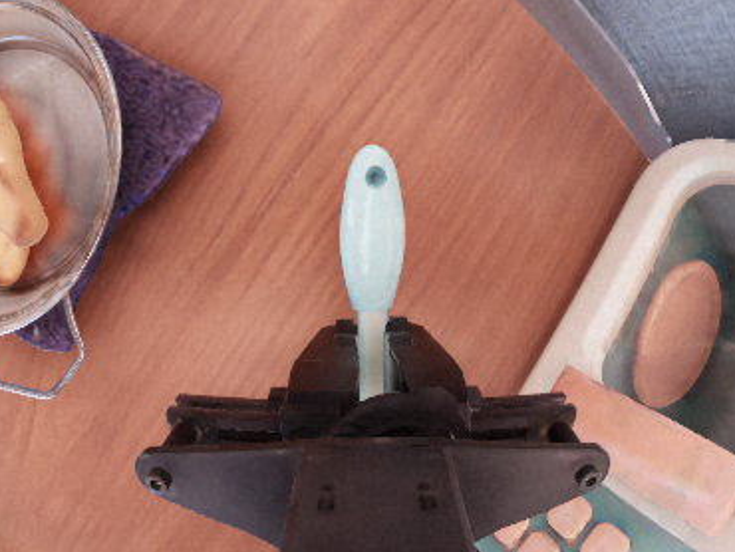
(1) Could you estimate how far the spot at 50,153 is from the camera (centimetres)?
Solution: I'd say 11.8 cm.
(2) I want to know how far the spot at 10,336 is from the camera. I need it in centimetres.
Solution: Approximately 13.8 cm.
(3) Which has the larger distance to the camera, the spot at 0,475 or the spot at 56,275?
Solution: The spot at 0,475, it's more distant.
(4) Between the spot at 163,368 and the spot at 658,94, what's closest to the camera?
Solution: the spot at 163,368
(5) Can you tell how far the spot at 567,112 is from the camera (centimetres)?
Solution: The spot at 567,112 sits about 19.2 cm away.
